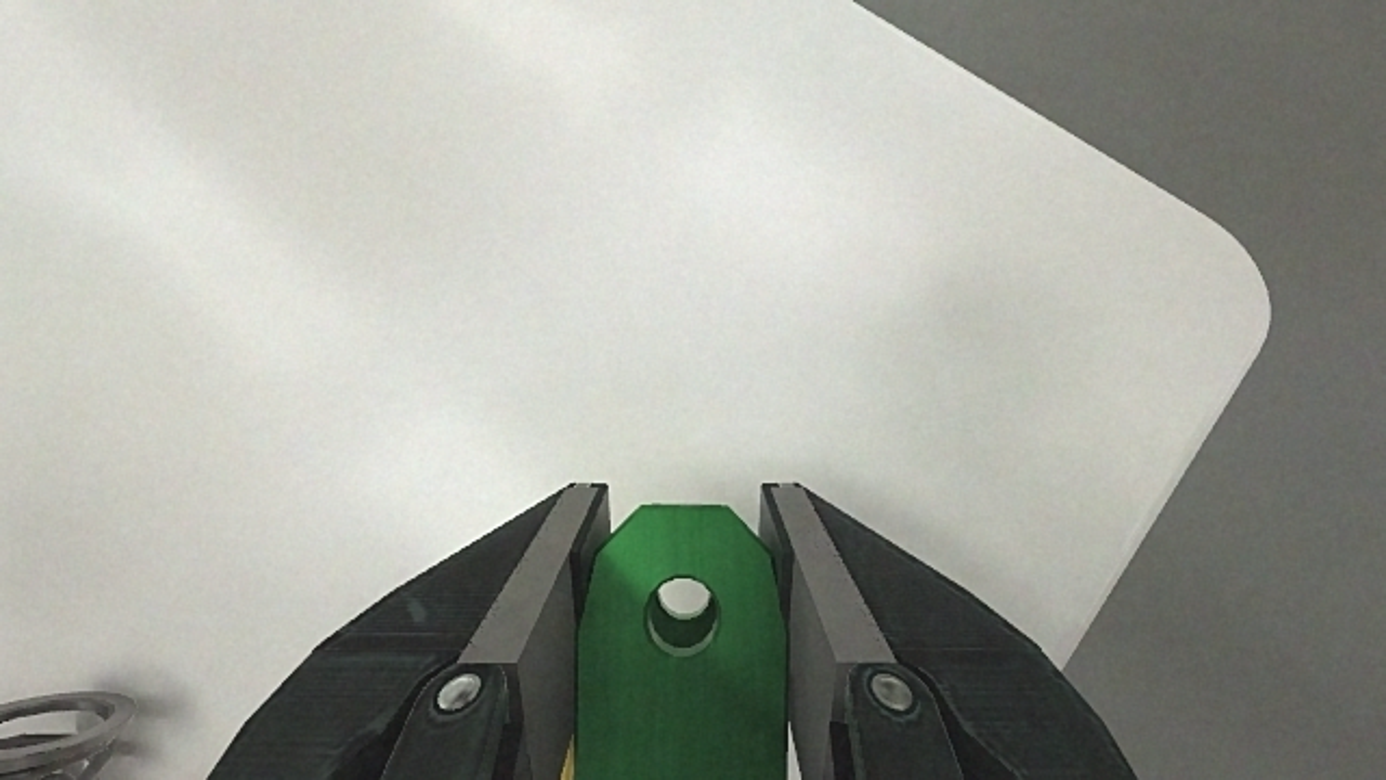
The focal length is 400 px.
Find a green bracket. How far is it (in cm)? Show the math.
Position in the image: (672, 718)
Opposite edges: (574, 641), (790, 641)
Apparent size = 790 − 574 = 216 px
True size ≈ 3.2 cm
Depth = focal length × true size / apparent size = 400 × 3.2 / 216 = 5.9 cm
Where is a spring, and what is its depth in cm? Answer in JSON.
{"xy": [42, 765], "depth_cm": 9.2}
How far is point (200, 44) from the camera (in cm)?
17.9
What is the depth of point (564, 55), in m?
0.18
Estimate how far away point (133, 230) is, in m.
0.15
